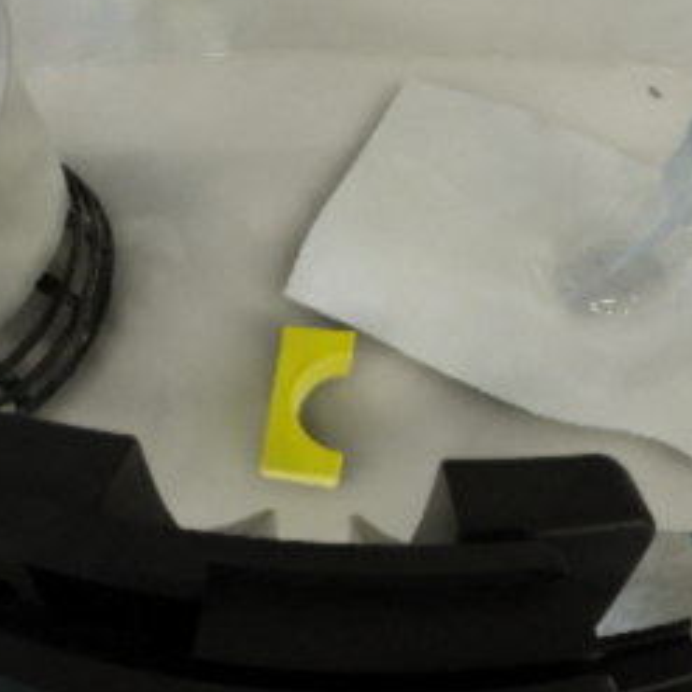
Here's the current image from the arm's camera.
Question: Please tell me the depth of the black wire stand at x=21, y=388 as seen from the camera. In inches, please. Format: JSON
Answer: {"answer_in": 8.7}

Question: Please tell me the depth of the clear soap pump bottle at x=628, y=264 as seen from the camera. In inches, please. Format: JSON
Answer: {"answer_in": 9.0}

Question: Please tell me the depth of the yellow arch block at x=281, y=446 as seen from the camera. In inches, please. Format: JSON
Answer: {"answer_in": 8.4}

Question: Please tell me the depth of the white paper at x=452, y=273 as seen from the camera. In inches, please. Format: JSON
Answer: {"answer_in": 10.4}

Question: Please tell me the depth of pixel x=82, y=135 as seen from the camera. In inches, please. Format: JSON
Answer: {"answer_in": 11.7}

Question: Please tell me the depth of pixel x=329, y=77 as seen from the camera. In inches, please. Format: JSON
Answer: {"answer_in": 12.8}

